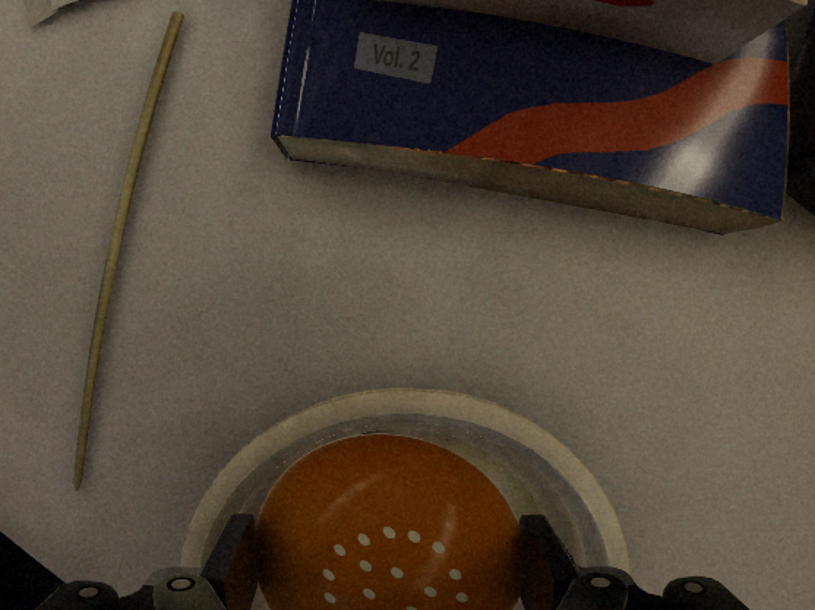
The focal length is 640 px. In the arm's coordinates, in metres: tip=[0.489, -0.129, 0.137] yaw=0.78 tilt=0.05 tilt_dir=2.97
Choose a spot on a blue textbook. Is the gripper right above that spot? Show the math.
Blue textbook: at (622, 116)
Where the gripper would land: (392, 459)
Gap right in the picture: about 0.078 m
Gap up in the picture: about 0.127 m
Picture right, in the arm's axes = (cos(yaw), sin(yaw)) = (cos(0.78), sin(0.78)) = (0.711, 0.703)
Picture up, in the arm's axes = (-sin(yaw), cos(yaw)) = (-0.703, 0.711)
Move = gap right * picture right + gap up * picture up = 0.078 * (0.711, 0.703) + 0.127 * (-0.703, 0.711) = (-0.034, 0.145) m
Target = tip + move = (0.489, -0.129) + (-0.034, 0.145) = (0.455, 0.016) m
Length of the move = sqrt((-0.034)^2 + 0.145^2) = 0.149 m
Lined up (within 0.02 m)? 0.149 >= 0.02, so no
